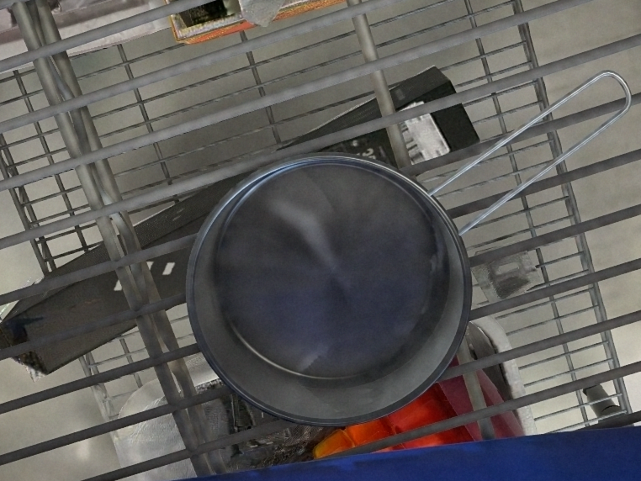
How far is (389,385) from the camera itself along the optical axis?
345mm

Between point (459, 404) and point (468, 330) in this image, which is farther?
point (468, 330)

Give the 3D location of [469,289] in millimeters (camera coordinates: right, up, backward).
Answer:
(51, -17, -321)

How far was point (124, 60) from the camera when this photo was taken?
92.3 cm

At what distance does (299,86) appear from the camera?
0.335 m

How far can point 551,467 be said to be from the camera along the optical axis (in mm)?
326

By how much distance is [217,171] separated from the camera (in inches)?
13.51

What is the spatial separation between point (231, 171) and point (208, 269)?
36 millimetres

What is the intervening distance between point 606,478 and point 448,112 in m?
0.523

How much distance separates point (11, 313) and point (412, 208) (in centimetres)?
62.0

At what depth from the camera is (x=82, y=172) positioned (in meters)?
0.344

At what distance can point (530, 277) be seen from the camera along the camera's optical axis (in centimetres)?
94.7

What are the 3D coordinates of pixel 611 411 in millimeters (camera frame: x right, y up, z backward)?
(315, -185, -1011)

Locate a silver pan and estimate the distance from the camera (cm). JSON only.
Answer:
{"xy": [359, 287], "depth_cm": 35.0}

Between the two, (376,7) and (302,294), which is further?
(302,294)

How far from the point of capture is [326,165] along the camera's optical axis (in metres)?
0.340

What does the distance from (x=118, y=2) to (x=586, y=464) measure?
0.548 m
